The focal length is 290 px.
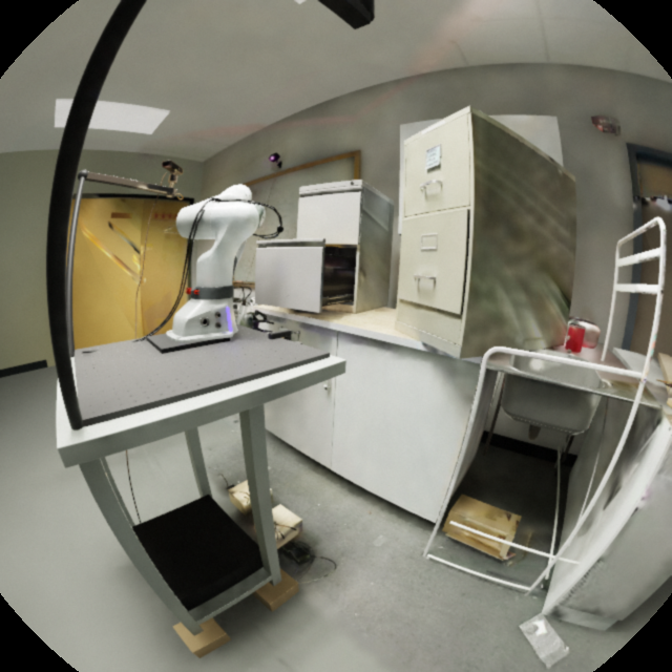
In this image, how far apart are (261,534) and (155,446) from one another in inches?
51.65

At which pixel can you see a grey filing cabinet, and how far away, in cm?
[345, 254], 191.9 cm

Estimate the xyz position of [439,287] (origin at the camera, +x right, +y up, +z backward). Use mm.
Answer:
(318, 150, -850)

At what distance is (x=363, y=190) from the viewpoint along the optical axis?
1.320 metres

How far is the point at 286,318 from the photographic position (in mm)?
1446

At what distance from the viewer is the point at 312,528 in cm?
112.3

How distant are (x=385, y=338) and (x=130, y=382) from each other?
83.9cm

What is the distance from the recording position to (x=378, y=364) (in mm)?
1127

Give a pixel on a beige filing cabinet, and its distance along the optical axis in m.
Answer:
(485, 189), 0.688 m

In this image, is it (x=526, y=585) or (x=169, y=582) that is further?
(x=526, y=585)

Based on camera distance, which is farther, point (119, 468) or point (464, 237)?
point (119, 468)

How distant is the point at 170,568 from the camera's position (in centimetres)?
59.2

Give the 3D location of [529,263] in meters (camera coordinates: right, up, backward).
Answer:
(0.656, 0.247, -0.816)

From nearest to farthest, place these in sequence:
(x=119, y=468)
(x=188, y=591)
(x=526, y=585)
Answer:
(x=188, y=591), (x=526, y=585), (x=119, y=468)

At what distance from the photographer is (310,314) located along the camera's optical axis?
1390 mm

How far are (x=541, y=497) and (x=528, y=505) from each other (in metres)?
0.129

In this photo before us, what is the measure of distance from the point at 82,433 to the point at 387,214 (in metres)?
1.725

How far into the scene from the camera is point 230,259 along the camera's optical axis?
77.3 centimetres

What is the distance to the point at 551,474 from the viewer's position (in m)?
1.369
